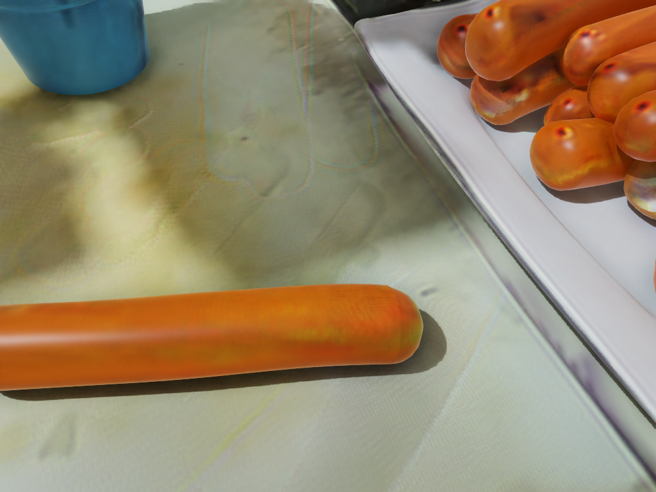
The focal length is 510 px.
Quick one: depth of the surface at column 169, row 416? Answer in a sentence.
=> From the viewpoint of this photo, the surface at column 169, row 416 is 13.9 cm away.
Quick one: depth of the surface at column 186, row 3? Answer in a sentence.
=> From the viewpoint of this photo, the surface at column 186, row 3 is 26.0 cm away.
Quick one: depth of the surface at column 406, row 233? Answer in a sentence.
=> From the viewpoint of this photo, the surface at column 406, row 233 is 18.1 cm away.
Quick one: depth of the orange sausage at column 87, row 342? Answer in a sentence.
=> From the viewpoint of this photo, the orange sausage at column 87, row 342 is 12.8 cm away.
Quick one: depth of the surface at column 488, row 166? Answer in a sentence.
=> From the viewpoint of this photo, the surface at column 488, row 166 is 18.5 cm away.
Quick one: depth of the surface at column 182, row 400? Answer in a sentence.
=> From the viewpoint of this photo, the surface at column 182, row 400 is 14.2 cm away.
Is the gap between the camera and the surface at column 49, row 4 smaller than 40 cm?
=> yes
